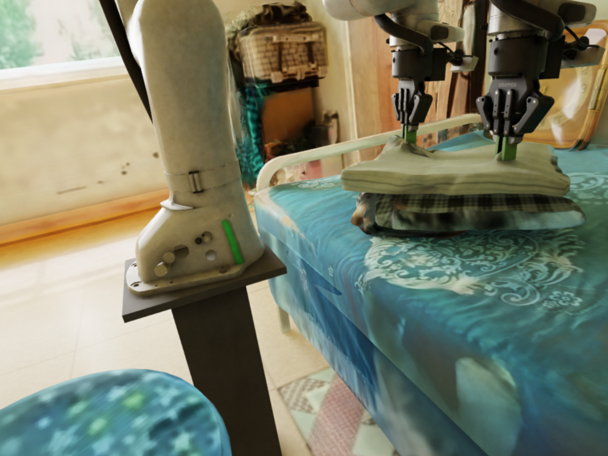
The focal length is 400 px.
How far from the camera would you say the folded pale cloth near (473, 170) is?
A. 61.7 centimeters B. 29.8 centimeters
A. 61.7 centimeters
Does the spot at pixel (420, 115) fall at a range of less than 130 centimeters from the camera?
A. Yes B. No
A. Yes
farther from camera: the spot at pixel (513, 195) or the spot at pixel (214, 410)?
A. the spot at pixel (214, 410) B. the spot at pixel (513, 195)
B. the spot at pixel (513, 195)
